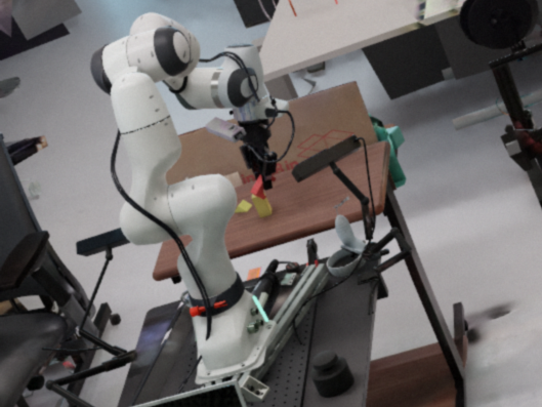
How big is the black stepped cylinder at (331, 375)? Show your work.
True size ≈ 9.7 cm
Edge pixels: (320, 352), (340, 394)
Size in pixels = √((340 − 320)² + (394 − 352)²) = 47 px
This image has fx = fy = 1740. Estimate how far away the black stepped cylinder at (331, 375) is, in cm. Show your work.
Distance from the camera = focal length × true size ÷ size in pixels = 1740 × 9.7 ÷ 47 = 359.1 cm
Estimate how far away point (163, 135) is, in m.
3.594
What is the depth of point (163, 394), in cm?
383.8
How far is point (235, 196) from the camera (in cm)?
364.3
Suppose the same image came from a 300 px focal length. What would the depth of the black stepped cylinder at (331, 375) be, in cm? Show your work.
Distance from the camera = focal length × true size ÷ size in pixels = 300 × 9.7 ÷ 47 = 61.9 cm
